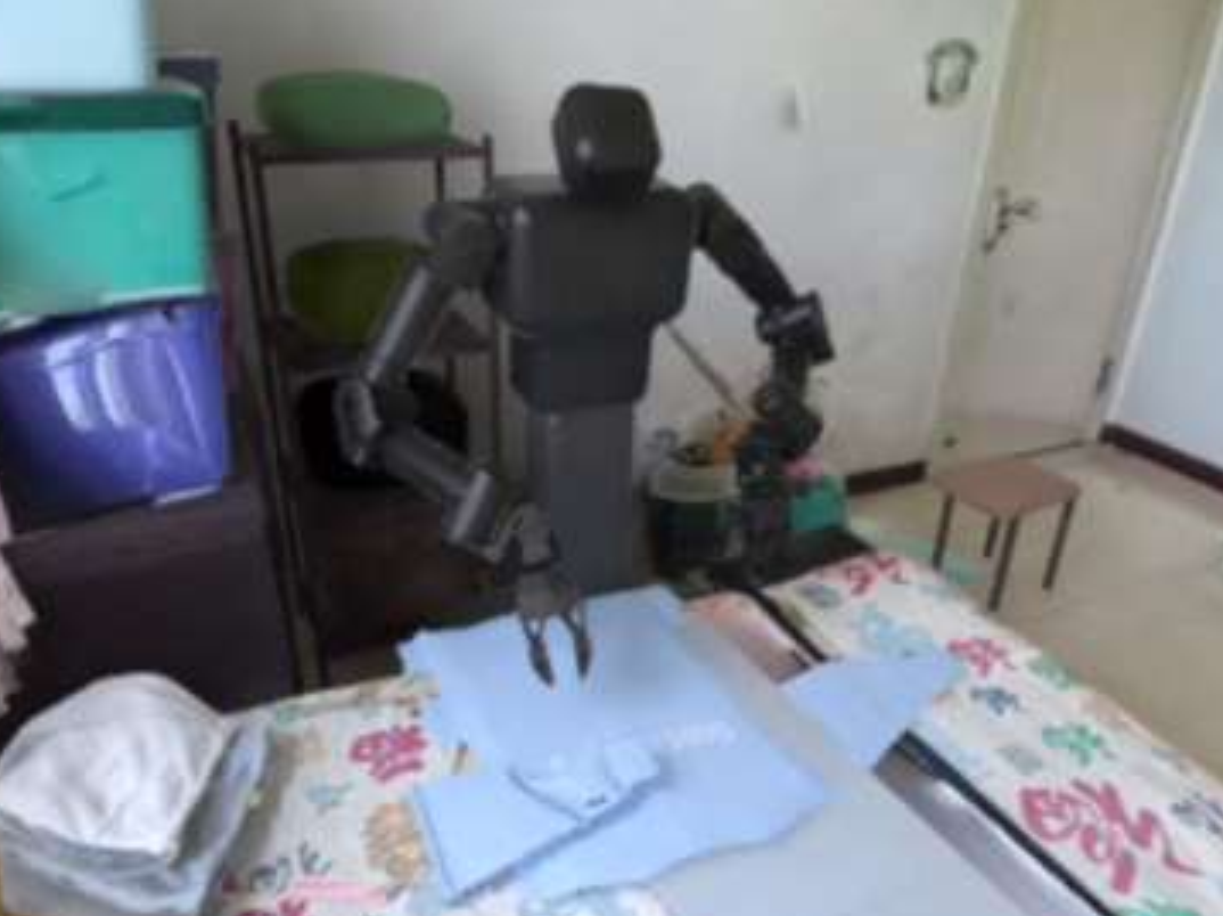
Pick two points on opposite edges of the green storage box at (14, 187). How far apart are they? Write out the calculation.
Physical size ≈ 27.6 cm
Edges: (11, 93), (20, 317)
Size in the image = sqrt((20 - 11)^2 + (317 - 93)^2) = 224 px
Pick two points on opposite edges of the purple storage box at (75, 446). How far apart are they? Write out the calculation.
Physical size ≈ 30.1 cm
Edges: (56, 315), (87, 522)
Size in the image = sqrt((87 - 56)^2 + (522 - 315)^2) = 209 px
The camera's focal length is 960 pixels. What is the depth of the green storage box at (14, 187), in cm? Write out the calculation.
Depth = focal length * physical size / size in the image = 960 * 27.6 / 224 = 118.3 cm
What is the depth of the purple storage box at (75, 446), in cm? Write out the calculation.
Depth = focal length * physical size / size in the image = 960 * 30.1 / 209 = 138.3 cm
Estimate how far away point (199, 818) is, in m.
1.248
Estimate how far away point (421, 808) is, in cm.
132.7
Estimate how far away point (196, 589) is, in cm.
150.4
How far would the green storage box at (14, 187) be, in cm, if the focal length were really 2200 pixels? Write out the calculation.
Depth = focal length * physical size / size in the image = 2200 * 27.6 / 224 = 271.1 cm
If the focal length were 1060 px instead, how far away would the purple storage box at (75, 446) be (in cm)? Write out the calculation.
Depth = focal length * physical size / size in the image = 1060 * 30.1 / 209 = 152.7 cm
